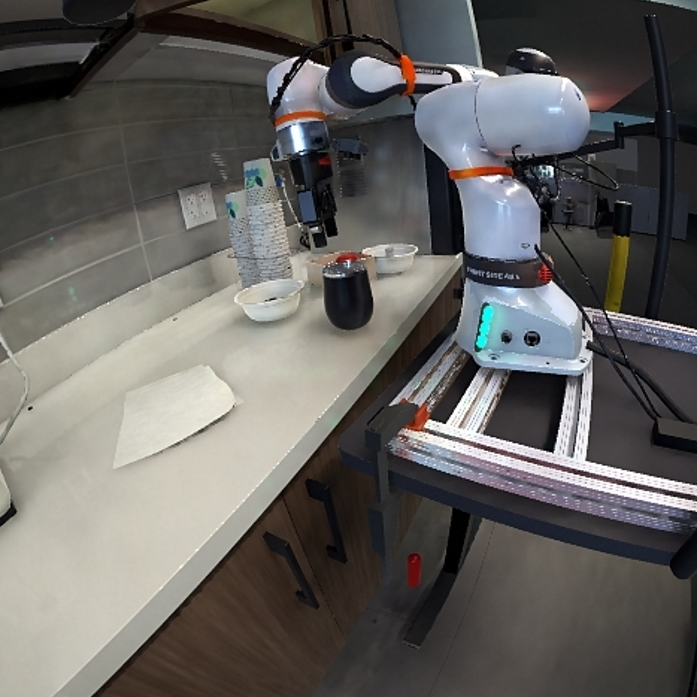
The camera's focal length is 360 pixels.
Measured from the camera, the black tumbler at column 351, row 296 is 598 millimeters away.
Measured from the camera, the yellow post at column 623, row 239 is 973 millimeters away.
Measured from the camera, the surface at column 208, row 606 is 311 millimeters away.
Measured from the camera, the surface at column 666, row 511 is 232 millimeters away.
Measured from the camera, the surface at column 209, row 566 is 289 millimeters away.
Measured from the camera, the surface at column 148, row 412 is 474 millimeters away.
